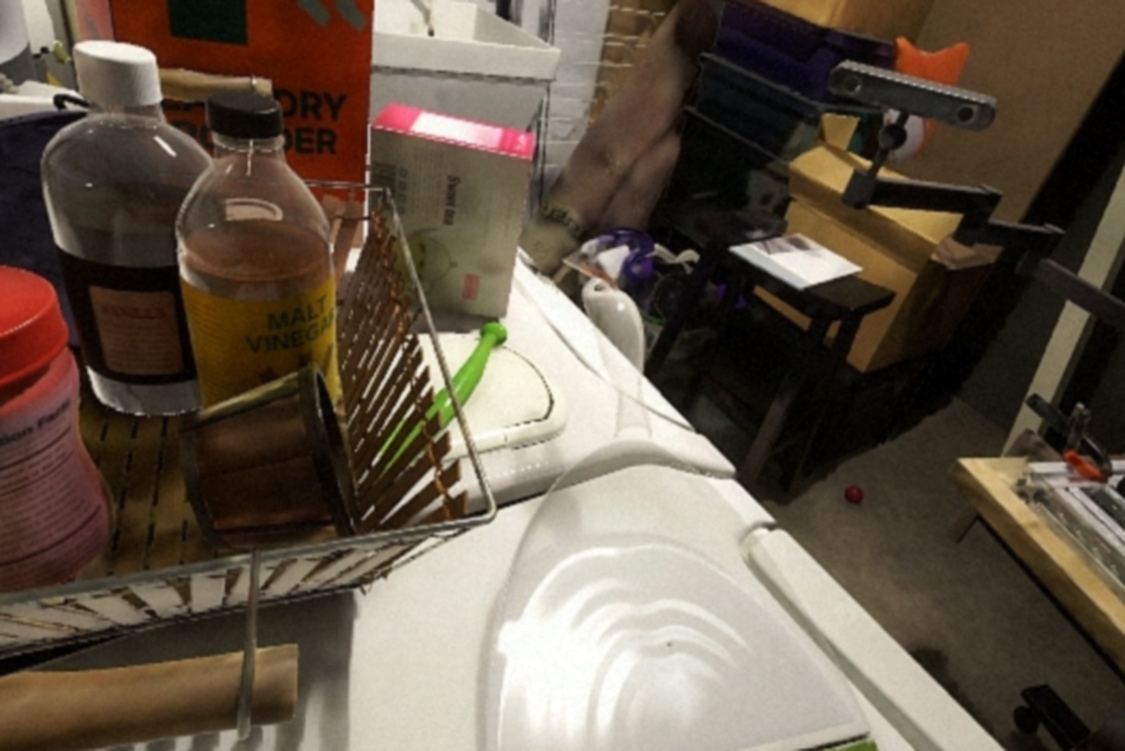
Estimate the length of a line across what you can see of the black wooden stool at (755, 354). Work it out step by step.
Real size ≈ 46.4 cm
Endpoints: (671, 310), (831, 395)
Apparent size = √((831 − 671)² + (395 − 310)²) = 181 px
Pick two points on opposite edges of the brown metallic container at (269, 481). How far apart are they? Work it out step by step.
Real size ≈ 6.9 cm
Endpoints: (247, 391), (285, 545)
Apparent size = √((285 − 247)² + (545 − 391)²) = 159 px
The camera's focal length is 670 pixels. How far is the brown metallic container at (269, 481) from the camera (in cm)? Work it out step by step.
Depth = focal length × real size ÷ apparent size = 670 × 6.9 ÷ 159 = 29.1 cm
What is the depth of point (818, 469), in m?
2.045
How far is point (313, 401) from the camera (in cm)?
28.5
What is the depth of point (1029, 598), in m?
1.813
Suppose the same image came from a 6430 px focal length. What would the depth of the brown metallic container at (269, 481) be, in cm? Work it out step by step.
Depth = focal length × real size ÷ apparent size = 6430 × 6.9 ÷ 159 = 279.0 cm
